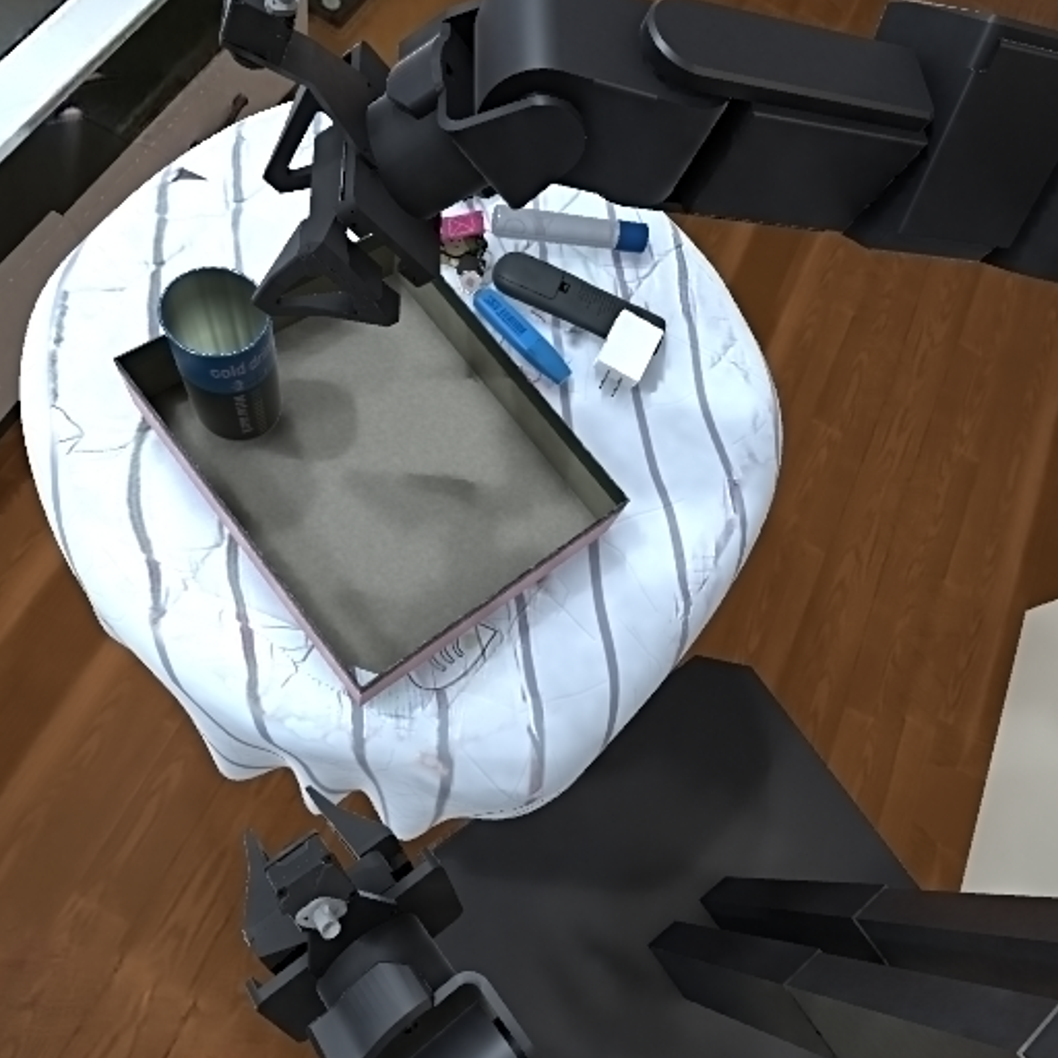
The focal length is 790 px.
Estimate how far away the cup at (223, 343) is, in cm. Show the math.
Physical size ≈ 12.4 cm
Edge pixels: (195, 269), (259, 437)
Apparent size = √((259 - 195)² + (437 - 269)²) = 180 px
Depth = focal length · physical size / apparent size = 790 · 12.4 / 180 = 54.4 cm
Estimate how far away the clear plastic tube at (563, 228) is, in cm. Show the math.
Physical size ≈ 11.2 cm
Edge pixels: (492, 220), (617, 235)
Apparent size = √((617 - 492)² + (235 - 220)²) = 126 px
Depth = focal length · physical size / apparent size = 790 · 11.2 / 126 = 70.2 cm
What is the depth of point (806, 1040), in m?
0.737
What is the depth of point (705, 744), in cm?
113.9
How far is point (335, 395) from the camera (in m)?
0.627
